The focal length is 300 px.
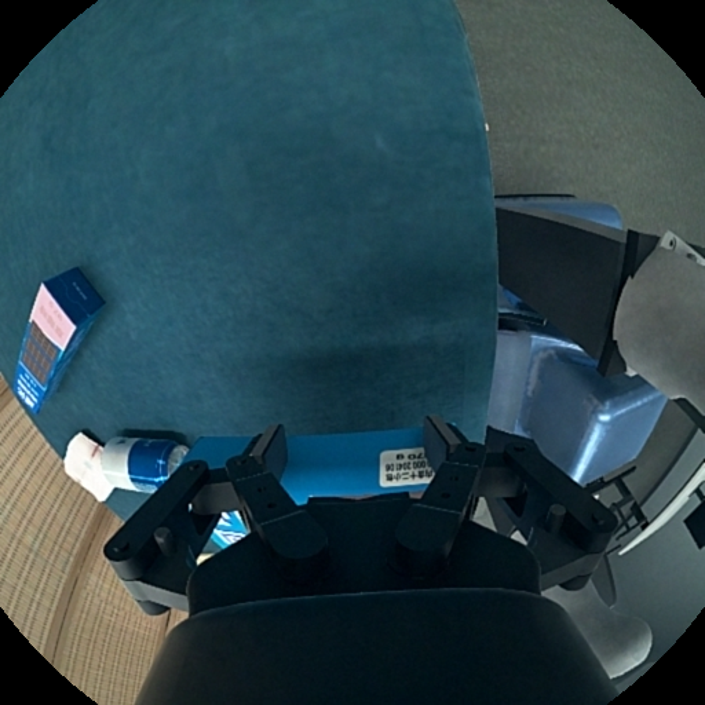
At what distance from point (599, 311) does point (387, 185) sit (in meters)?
0.271

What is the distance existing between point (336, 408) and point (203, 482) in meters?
0.191

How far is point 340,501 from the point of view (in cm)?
8.2

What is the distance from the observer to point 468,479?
76 mm

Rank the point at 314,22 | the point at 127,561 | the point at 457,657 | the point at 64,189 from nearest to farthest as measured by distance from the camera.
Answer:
the point at 457,657 < the point at 127,561 < the point at 314,22 < the point at 64,189

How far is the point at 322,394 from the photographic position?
0.884ft

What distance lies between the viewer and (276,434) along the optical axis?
0.430 ft

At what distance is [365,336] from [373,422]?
9.6 cm

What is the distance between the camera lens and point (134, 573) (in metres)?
0.046

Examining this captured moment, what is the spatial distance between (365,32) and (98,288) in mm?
302

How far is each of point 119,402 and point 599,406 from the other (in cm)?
59.8

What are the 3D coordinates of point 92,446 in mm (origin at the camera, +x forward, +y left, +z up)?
(294, 365, -133)

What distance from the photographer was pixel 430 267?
8.40 inches

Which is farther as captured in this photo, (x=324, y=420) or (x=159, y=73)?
(x=324, y=420)

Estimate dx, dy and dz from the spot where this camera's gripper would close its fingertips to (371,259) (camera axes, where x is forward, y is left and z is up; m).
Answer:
(0.058, -0.012, 0.111)

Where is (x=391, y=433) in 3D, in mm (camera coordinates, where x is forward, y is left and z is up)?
(161, -22, -45)

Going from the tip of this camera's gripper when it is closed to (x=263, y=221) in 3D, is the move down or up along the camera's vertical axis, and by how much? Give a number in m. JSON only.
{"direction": "up", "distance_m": 0.136}

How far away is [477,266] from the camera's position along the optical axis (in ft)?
0.699

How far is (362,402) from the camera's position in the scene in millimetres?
276

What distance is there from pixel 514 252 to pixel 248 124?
1.415ft

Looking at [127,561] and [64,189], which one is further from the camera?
[64,189]

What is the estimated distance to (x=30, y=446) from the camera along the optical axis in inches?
16.95

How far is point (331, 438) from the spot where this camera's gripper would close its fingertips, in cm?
1.7

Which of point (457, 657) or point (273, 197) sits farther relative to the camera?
point (273, 197)

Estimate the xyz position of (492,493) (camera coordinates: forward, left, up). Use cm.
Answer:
(9.8, -5.4, -5.4)

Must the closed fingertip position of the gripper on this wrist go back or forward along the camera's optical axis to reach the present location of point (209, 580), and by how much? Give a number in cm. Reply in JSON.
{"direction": "back", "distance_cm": 10.3}

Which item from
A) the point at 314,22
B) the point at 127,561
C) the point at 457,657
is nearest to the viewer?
the point at 457,657
